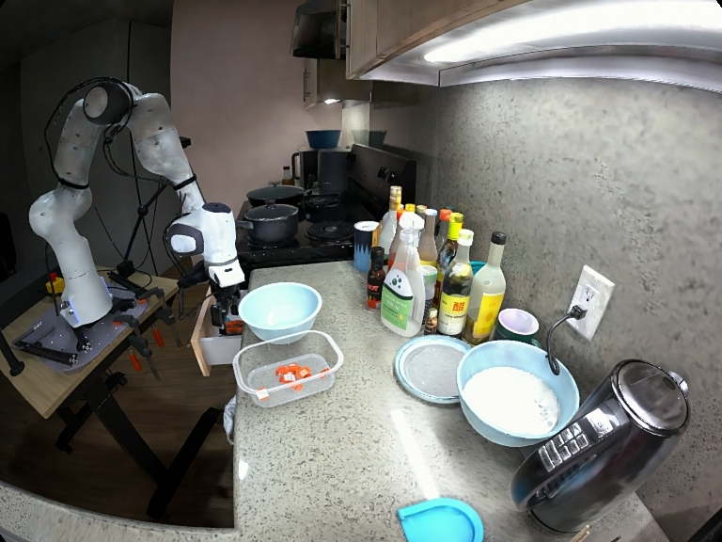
Between the clear spray bottle @ column 410, row 291 and the dark pot @ column 262, row 229, the object deeper in the scene is the dark pot.
Between the clear container @ column 274, row 352 and point column 353, row 168, the object deeper in the scene is point column 353, row 168.
Between the light blue bowl @ column 473, row 366 and point column 355, row 307, the object deeper in the scene is point column 355, row 307.
Between the cabinet door @ column 357, row 12 and point column 559, row 459, the object deeper in the scene is the cabinet door @ column 357, row 12.
Between point column 564, row 119 and point column 368, row 113, the object deeper in the scene is point column 368, row 113.
Between point column 561, row 256 and point column 610, row 231, the object deeper in the scene is point column 561, row 256.
